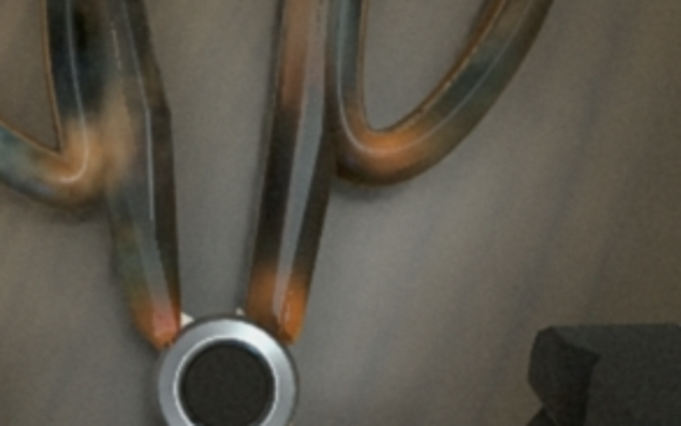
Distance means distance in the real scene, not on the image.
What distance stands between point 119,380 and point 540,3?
82 mm

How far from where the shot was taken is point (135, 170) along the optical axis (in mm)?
130

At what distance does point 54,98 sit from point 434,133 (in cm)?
5.4

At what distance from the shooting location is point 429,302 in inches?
5.79

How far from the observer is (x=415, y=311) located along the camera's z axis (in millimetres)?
146

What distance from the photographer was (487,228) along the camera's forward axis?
15.0 cm

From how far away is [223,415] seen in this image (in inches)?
5.06

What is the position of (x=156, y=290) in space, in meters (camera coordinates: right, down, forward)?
(-0.025, 0.011, 0.128)

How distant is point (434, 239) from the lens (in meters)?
0.148

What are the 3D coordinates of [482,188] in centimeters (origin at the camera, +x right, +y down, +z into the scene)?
(2.1, -0.4, 15.1)

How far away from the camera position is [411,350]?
0.146 meters

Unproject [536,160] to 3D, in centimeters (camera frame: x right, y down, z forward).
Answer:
(3.0, -0.8, 15.3)

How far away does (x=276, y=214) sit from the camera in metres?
0.132

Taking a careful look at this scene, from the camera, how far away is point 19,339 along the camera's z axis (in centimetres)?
13.7
